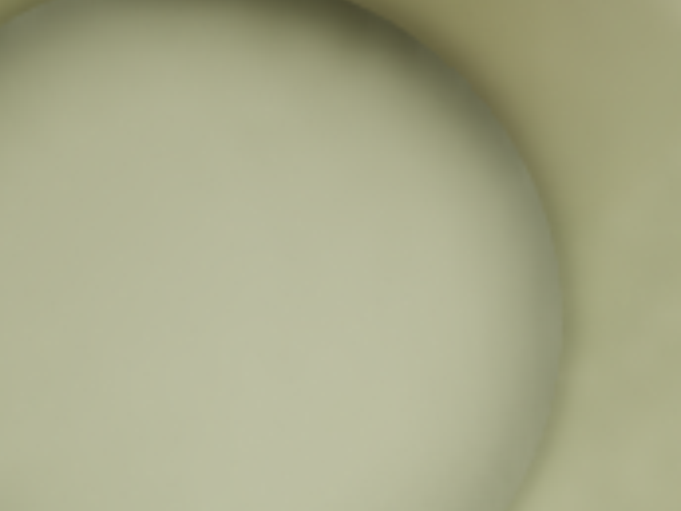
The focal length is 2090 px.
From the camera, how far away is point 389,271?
153 mm

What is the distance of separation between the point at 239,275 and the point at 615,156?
0.102ft

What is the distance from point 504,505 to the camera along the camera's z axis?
0.15 m

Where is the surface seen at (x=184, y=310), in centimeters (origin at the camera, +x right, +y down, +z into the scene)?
(-1.1, 0.4, 15.2)

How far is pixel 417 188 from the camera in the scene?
0.506 feet

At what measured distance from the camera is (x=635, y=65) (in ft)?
0.42

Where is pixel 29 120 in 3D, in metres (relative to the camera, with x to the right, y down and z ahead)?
(-0.023, -0.010, 0.155)

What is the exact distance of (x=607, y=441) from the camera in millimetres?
125

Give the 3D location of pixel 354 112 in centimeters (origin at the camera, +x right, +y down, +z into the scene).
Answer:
(0.1, -1.1, 15.6)

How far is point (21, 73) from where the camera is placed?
156 millimetres

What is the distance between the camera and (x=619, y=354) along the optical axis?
133 millimetres

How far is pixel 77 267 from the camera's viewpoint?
15.2cm

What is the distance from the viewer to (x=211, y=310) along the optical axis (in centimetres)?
15.2
